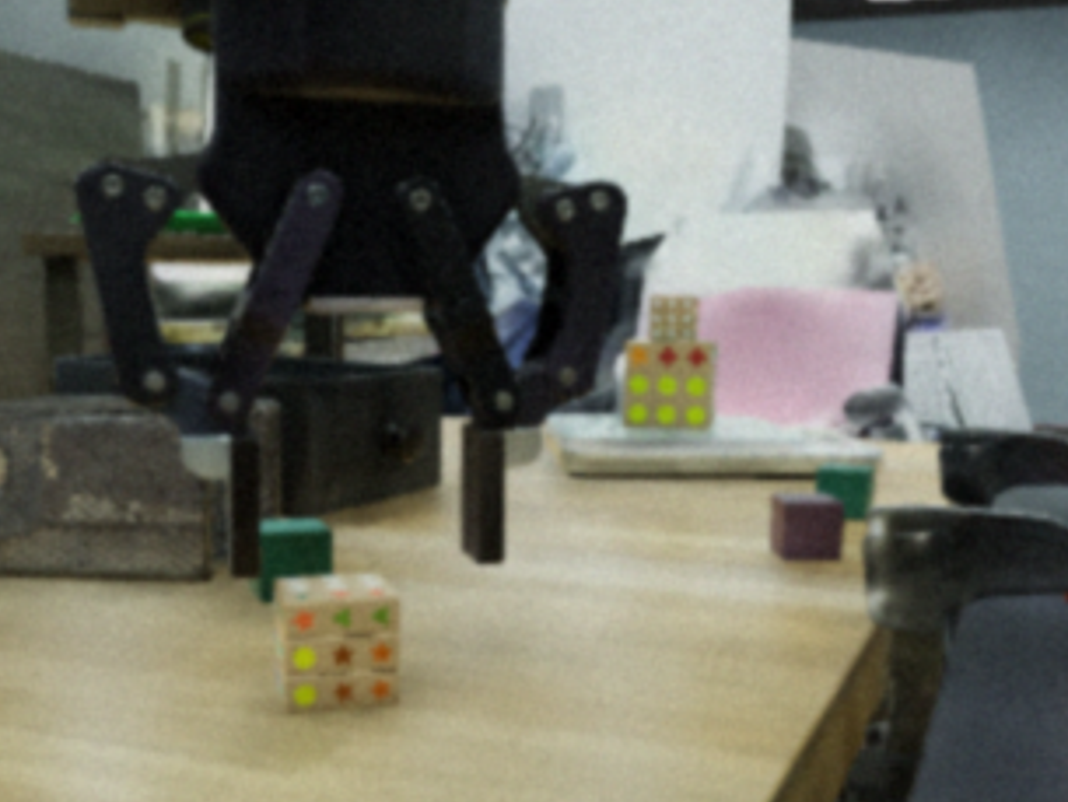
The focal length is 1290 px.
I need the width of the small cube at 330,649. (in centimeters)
3.1 centimeters
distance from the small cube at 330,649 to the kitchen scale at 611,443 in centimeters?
45.1 centimeters
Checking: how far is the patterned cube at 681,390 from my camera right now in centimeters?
82.1 centimeters
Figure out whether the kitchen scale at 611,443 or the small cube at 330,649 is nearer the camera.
The small cube
